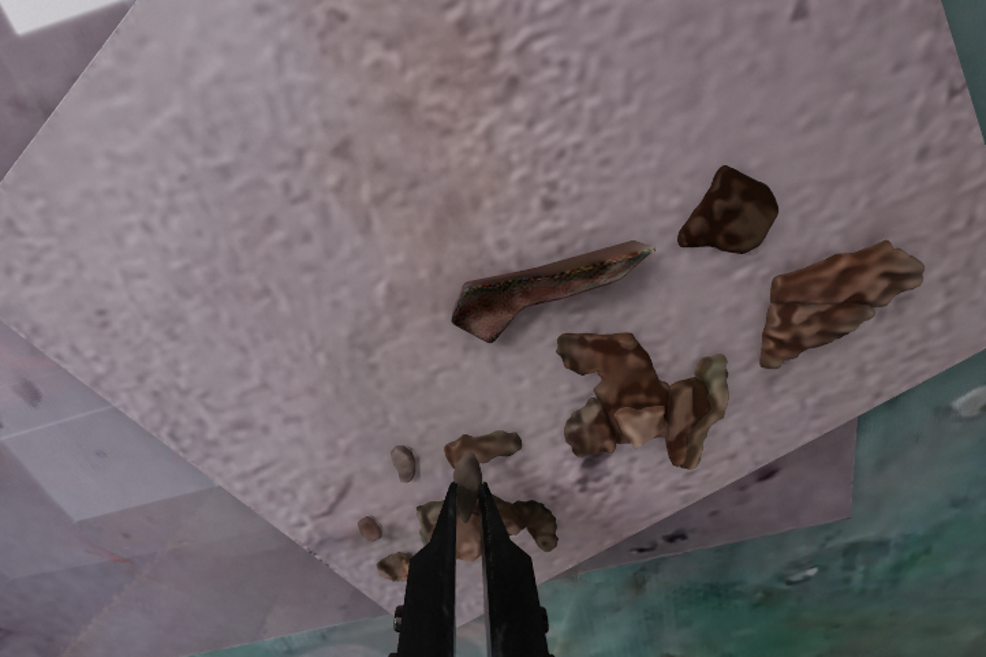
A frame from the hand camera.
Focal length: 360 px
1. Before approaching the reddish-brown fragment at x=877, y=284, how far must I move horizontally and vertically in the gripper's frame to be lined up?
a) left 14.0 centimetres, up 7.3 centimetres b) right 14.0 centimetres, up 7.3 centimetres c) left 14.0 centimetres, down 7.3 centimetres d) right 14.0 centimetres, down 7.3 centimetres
b) right 14.0 centimetres, up 7.3 centimetres
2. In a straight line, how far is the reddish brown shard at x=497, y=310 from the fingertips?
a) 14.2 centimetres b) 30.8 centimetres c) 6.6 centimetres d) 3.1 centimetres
c) 6.6 centimetres
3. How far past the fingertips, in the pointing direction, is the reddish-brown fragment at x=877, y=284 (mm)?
12 millimetres
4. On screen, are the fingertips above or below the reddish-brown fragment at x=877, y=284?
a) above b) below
b) below
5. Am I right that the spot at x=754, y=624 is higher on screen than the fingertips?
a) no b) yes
a) no
